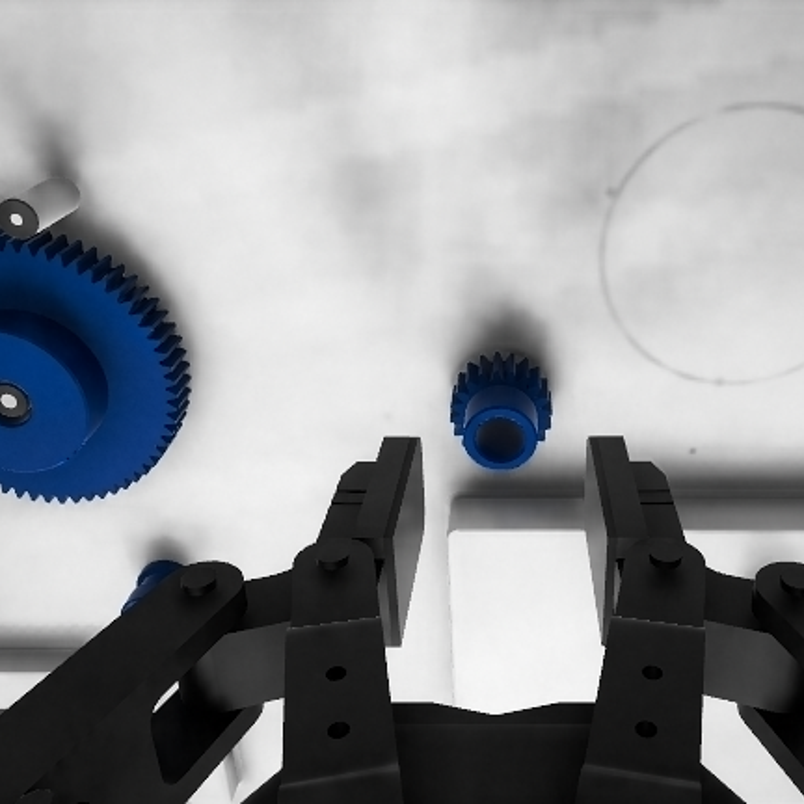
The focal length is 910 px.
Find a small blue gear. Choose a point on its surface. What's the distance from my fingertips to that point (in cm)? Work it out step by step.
Where the fingertips would meet: at (504, 493), depth ≈ 17.6 cm
Small blue gear: at (494, 391), depth ≈ 19.3 cm
Forward = object depth − fingertip depth = 19.3 − 17.6 = 1.7 cm
Right of the fingertips ≈ -0.2 cm
Down from the fingertips ≈ -2.0 cm
Straight-line distance = √(forward² + right² + down²) = √(1.7² + (-0.2)² + (-2.0)²) = 2.6 cm
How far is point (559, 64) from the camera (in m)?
0.176
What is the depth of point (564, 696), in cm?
23.2
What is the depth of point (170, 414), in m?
0.201
